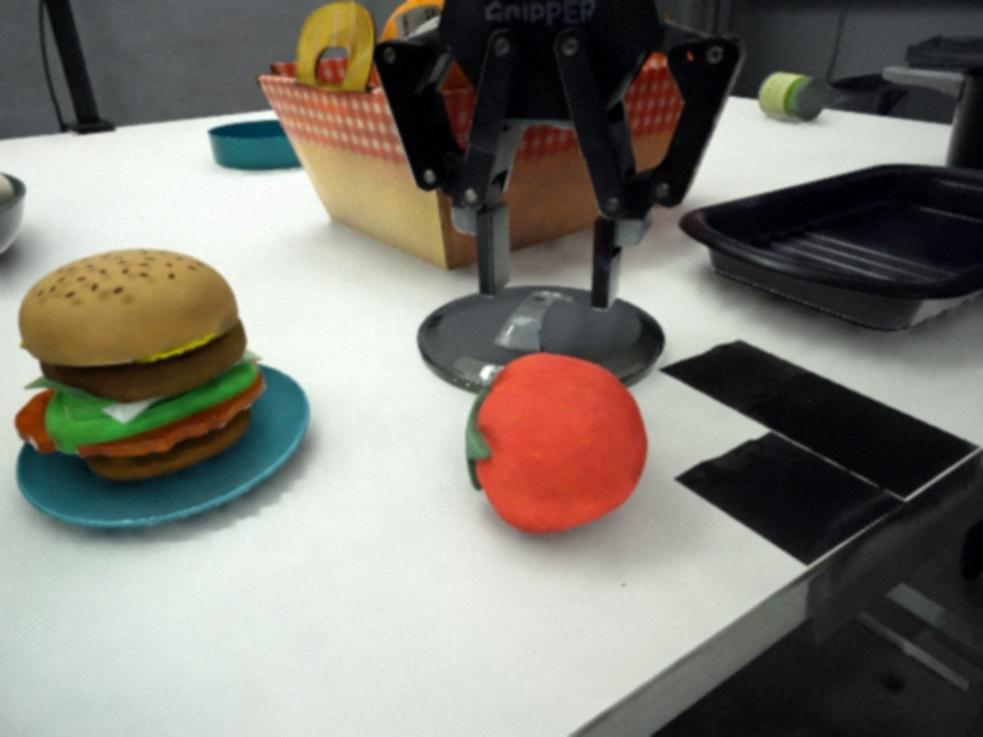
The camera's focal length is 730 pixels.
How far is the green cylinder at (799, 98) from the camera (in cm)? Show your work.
Actual size: about 7.3 cm
Edges: (758, 92), (826, 102)
Size in pixels = sqrt((826 - 758)^2 + (102 - 92)^2) = 69 px
Depth = focal length * actual size / size in pixels = 730 * 7.3 / 69 = 77.2 cm
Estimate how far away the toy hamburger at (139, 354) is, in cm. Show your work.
Actual size: about 7.5 cm
Edges: (139, 248), (139, 478)
Size in pixels = 478 - 248 = 230 px
Depth = focal length * actual size / size in pixels = 730 * 7.5 / 230 = 23.8 cm
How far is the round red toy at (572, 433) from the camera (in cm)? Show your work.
Actual size: about 5.4 cm
Edges: (467, 469), (640, 411)
Size in pixels = sqrt((640 - 467)^2 + (469 - 411)^2) = 182 px
Depth = focal length * actual size / size in pixels = 730 * 5.4 / 182 = 21.7 cm
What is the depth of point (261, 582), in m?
0.205
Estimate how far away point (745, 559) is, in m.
0.210
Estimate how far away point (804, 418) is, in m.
0.276
